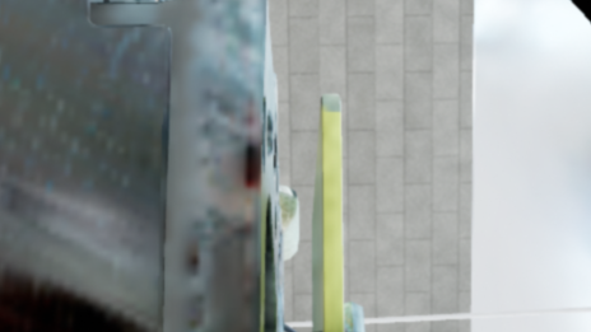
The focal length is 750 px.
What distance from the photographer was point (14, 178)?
0.125m

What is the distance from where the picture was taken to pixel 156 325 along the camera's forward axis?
4.66 inches

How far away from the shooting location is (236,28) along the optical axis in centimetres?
13.4

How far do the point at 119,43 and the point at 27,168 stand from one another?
0.027m

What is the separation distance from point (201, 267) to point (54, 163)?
3.1cm

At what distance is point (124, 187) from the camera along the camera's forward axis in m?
0.125

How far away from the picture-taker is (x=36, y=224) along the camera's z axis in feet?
0.404

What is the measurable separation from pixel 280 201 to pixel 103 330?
1.576 m

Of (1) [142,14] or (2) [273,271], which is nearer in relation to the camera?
(1) [142,14]

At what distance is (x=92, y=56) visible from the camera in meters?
0.131

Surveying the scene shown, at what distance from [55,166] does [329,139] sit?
0.049 metres

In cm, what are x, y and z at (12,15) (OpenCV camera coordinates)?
(-5.0, -2.7, 13.4)

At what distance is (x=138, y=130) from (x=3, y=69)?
0.026 metres

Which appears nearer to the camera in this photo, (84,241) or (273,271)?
(84,241)

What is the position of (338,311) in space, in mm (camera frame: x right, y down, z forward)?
(6, 20, 102)

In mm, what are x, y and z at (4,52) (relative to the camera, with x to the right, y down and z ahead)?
(-51, -20, 132)

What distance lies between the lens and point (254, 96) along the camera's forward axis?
0.426 feet

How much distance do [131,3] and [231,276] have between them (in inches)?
2.12

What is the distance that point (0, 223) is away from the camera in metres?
0.123

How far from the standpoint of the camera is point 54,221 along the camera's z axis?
0.123m

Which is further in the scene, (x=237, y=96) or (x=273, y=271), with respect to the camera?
(x=273, y=271)
